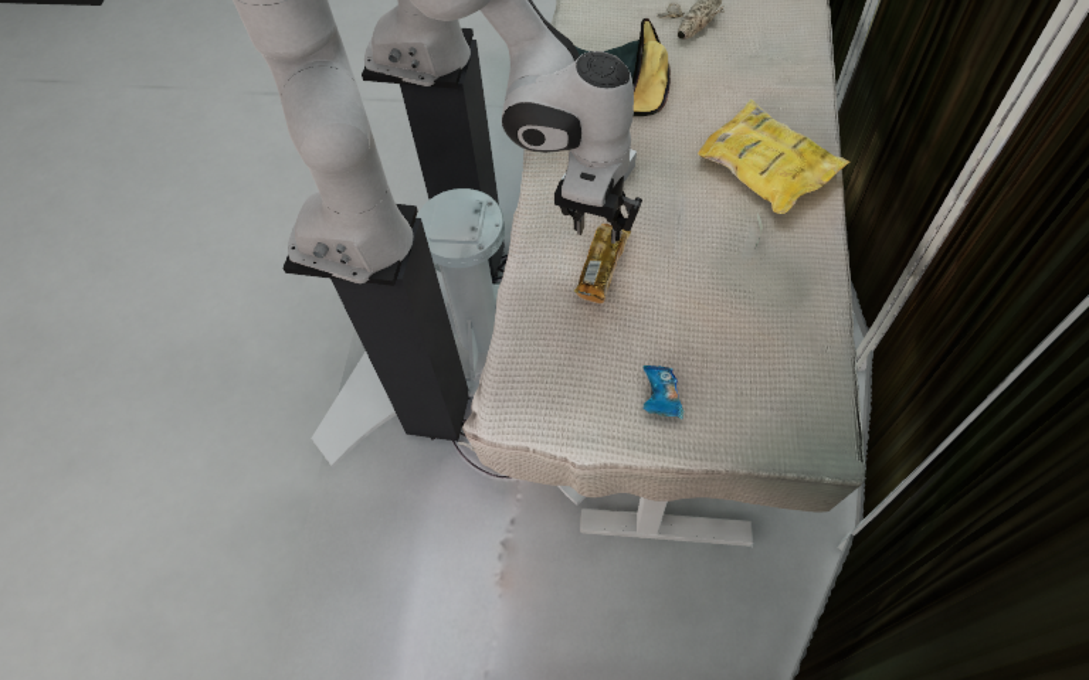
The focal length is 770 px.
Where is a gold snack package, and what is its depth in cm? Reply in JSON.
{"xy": [600, 272], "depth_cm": 129.1}
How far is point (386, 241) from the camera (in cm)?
132.6
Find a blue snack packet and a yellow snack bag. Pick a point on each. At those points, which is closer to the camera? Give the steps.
Blue snack packet: at (661, 386), depth ≈ 119.2 cm
Yellow snack bag: at (782, 165), depth ≈ 138.4 cm
Comparison: 119.2 < 138.4
Answer: blue snack packet
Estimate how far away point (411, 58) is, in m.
1.581
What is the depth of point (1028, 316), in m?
1.118
